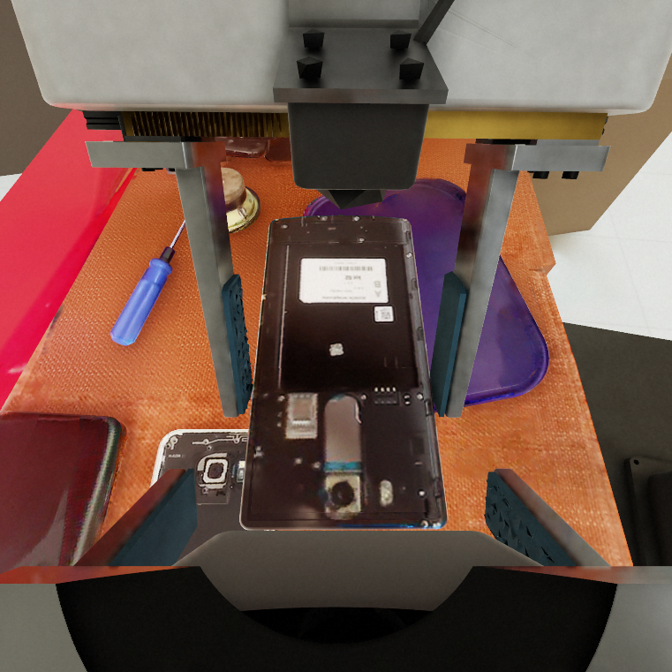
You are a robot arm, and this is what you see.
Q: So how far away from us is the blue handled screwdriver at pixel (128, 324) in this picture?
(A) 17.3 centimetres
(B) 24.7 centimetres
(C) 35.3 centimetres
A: B
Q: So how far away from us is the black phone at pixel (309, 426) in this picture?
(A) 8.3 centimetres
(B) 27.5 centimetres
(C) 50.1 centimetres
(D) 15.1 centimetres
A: D
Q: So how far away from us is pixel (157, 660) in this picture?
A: 1.4 centimetres.
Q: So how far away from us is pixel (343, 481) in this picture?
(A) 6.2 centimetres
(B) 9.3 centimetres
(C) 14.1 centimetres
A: C
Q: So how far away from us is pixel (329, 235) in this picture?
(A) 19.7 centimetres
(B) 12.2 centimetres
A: A
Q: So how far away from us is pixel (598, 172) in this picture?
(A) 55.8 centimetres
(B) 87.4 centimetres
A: B
